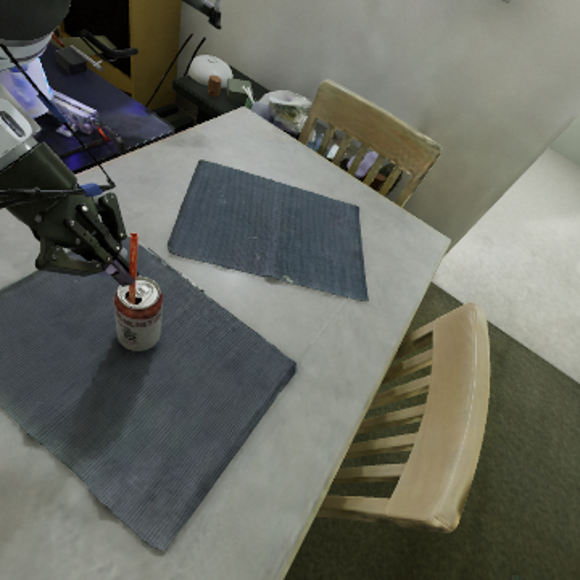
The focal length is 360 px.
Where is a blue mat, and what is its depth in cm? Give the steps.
Position in the image: (62, 353)
Endpoints: (22, 277), (230, 461)
Span in the image = sqrt((230 - 22)^2 + (461 - 277)^2) = 278 px
Real span: about 44.4 cm
Distance = focal length * real span / span in the image = 360 * 44.4 / 278 = 57.5 cm
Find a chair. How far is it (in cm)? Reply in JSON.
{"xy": [463, 364], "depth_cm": 62.2}
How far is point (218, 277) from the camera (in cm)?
71.2
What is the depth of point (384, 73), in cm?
162.8
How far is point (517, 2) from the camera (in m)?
1.27
